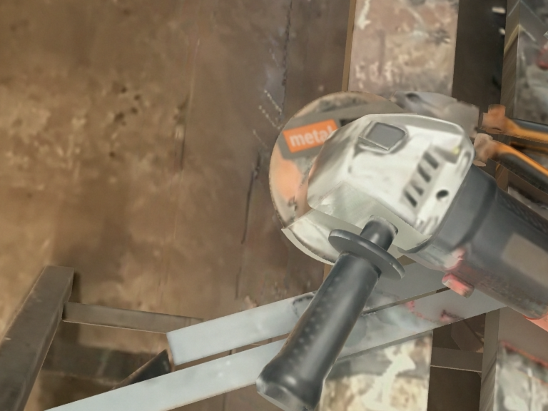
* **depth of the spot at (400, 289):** 74.5 centimeters
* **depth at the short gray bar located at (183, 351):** 72.8 centimeters
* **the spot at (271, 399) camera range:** 65.0 centimeters
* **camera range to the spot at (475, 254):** 67.3 centimeters
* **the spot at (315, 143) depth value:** 73.2 centimeters
